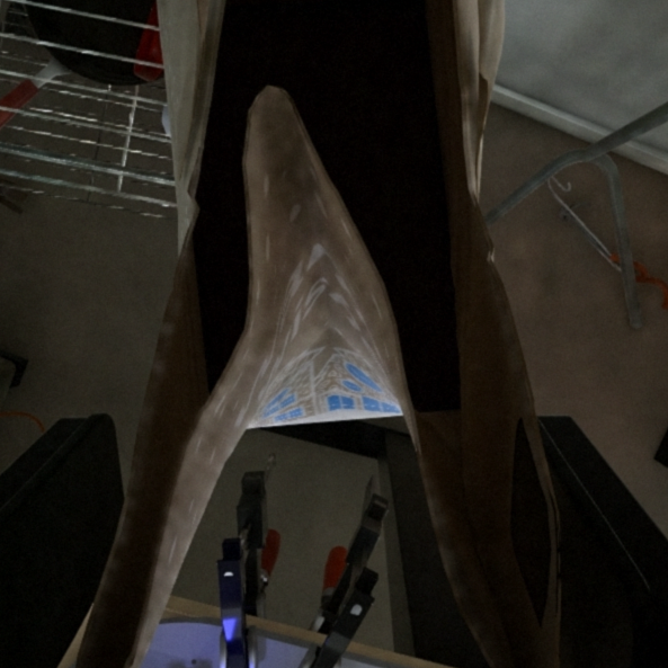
* **the brown paper bag at pixel <374, 221> distance from lens:** 0.408 meters
* **point-to-point distance the brown paper bag at pixel <374, 221>–the surface at <391, 15>:** 0.150 meters
* **est. distance the surface at <511, 134> to the surface at <617, 162>:** 0.276 meters
* **the surface at <534, 349> distance from viewpoint:** 1.475 meters
